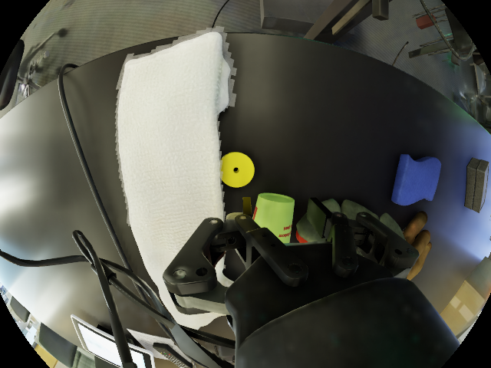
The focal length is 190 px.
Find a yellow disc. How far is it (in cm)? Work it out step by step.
Pixel: (244, 165)
Endpoints: (237, 151), (237, 186)
Size in pixels = 186 − 151 = 35 px
True size ≈ 3.5 cm
Distance = focal length × true size / size in pixels = 190 × 3.5 / 35 = 19.0 cm
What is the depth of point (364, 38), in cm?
71.7
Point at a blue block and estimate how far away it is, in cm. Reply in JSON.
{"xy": [410, 175], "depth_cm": 18.1}
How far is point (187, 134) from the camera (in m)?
0.150
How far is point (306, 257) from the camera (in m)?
0.084
